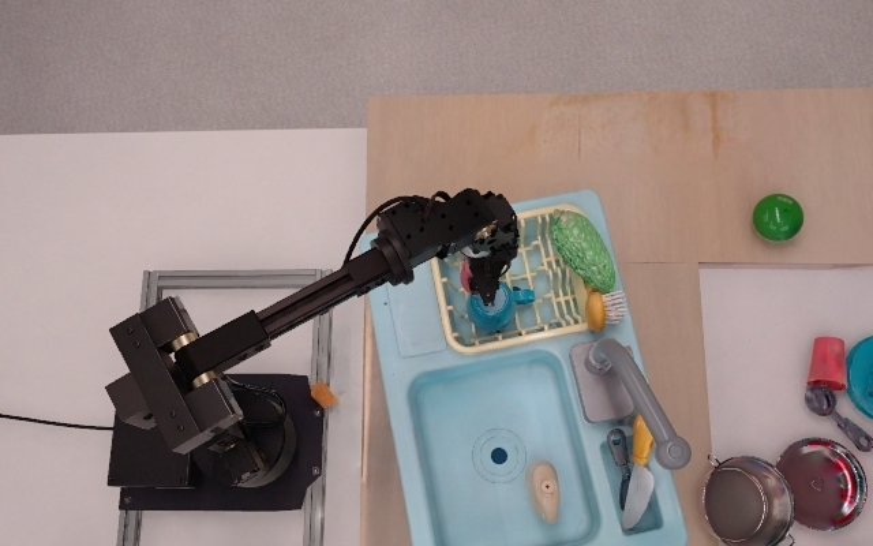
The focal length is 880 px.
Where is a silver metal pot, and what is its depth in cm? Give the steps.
Position in the image: (755, 498)
Endpoints: (695, 499), (793, 499)
Apparent size = 793 - 695 = 98 px
Real size: about 10.2 cm
Depth = focal length * real size / apparent size = 880 * 10.2 / 98 = 91.6 cm
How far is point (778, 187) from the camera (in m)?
1.072
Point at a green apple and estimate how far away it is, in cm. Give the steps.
Position in the image: (786, 220)
Endpoints: (777, 193), (777, 241)
Apparent size = 241 - 193 = 48 px
Real size: about 5.5 cm
Depth = focal length * real size / apparent size = 880 * 5.5 / 48 = 100.8 cm
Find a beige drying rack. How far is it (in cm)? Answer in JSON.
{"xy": [581, 299], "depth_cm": 95.4}
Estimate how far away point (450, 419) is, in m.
0.975
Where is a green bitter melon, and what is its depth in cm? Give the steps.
Position in the image: (595, 265)
Endpoints: (566, 262), (601, 238)
Apparent size = sqrt((601 - 566)^2 + (262 - 238)^2) = 42 px
Real size: about 4.4 cm
Depth = focal length * real size / apparent size = 880 * 4.4 / 42 = 92.2 cm
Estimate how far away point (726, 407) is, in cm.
101.6
